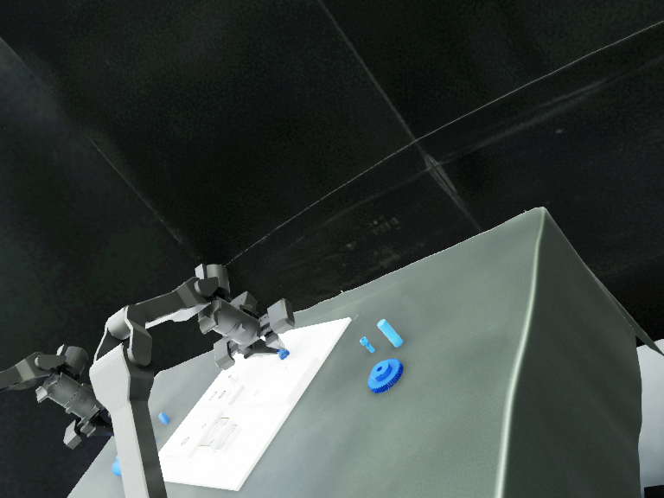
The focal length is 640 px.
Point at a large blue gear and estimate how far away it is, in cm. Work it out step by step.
Position in the image: (394, 367)
Endpoints: (370, 389), (399, 361)
Size in the image = √((399 − 370)² + (389 − 361)²) = 40 px
Physical size ≈ 6.2 cm
Depth = focal length × physical size ÷ size in the image = 640 × 6.2 ÷ 40 = 99.2 cm
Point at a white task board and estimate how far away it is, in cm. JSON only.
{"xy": [212, 444], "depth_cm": 117.0}
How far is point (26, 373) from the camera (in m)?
1.317
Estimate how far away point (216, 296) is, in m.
1.184
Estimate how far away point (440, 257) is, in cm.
121.1
